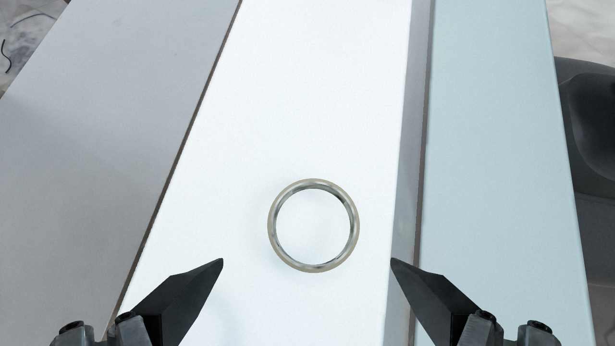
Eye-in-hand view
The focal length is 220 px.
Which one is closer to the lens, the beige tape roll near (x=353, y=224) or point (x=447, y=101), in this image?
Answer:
the beige tape roll near (x=353, y=224)
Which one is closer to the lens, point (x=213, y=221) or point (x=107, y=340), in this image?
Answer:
point (x=107, y=340)
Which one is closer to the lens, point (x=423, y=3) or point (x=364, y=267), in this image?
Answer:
point (x=364, y=267)
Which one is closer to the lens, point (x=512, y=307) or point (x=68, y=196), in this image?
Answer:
point (x=512, y=307)
